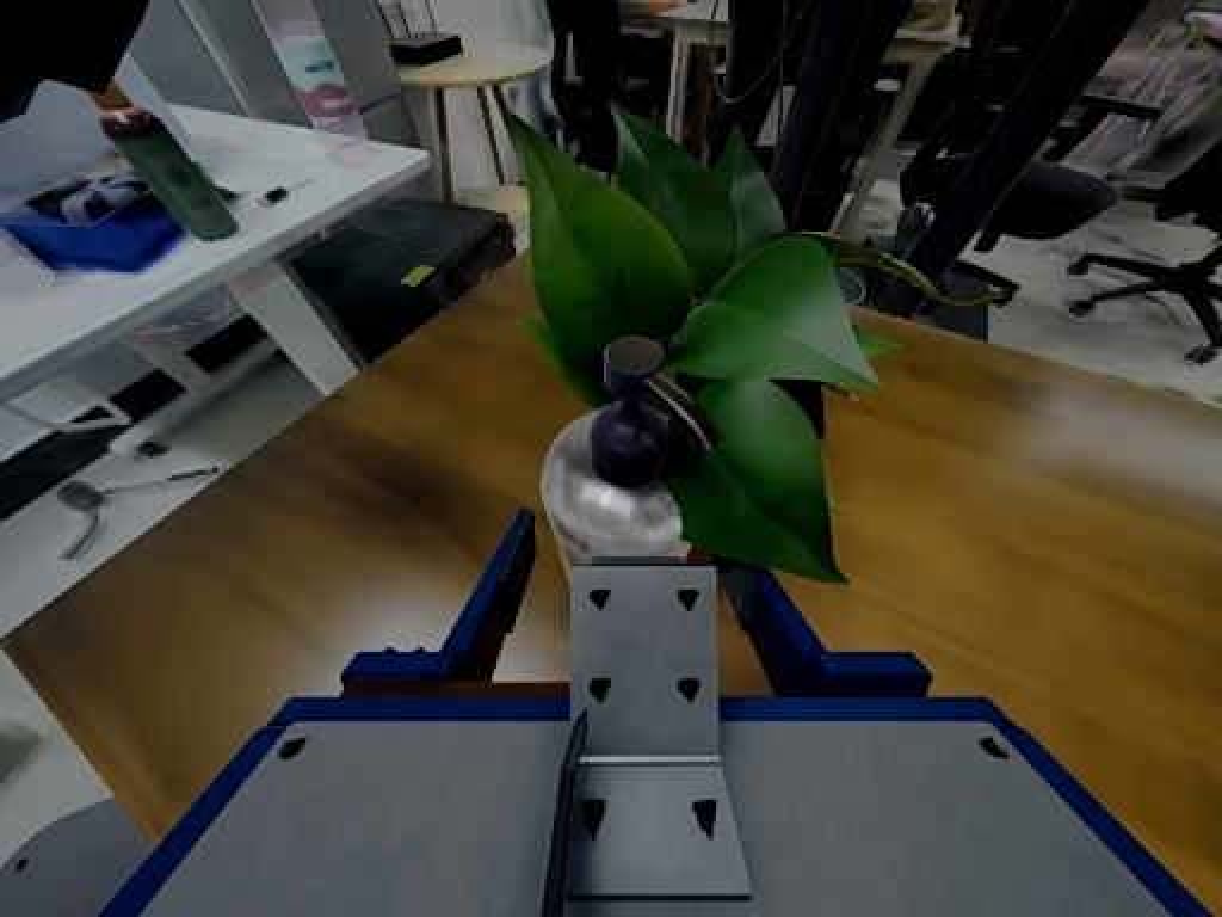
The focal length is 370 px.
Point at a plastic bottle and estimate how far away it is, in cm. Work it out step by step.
Location: (304, 56)
Opposite edges: (296, 90), (338, 68)
Size in pixels = √((338 - 296)² + (90 - 68)²) = 47 px
True size ≈ 6.5 cm
Distance = focal length × true size / size in pixels = 370 × 6.5 / 47 = 51.2 cm
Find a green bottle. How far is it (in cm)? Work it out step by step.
Location: (122, 125)
Opposite edges: (142, 179), (179, 146)
Size in pixels = √((179 - 142)² + (179 - 146)²) = 50 px
True size ≈ 5.4 cm
Distance = focal length × true size / size in pixels = 370 × 5.4 / 50 = 40.0 cm
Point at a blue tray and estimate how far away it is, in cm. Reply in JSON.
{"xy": [122, 251], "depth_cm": 40.8}
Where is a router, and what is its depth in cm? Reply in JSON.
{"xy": [428, 51], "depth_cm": 121.8}
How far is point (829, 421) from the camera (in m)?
0.320
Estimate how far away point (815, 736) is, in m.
0.073
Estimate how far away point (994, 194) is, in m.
0.409
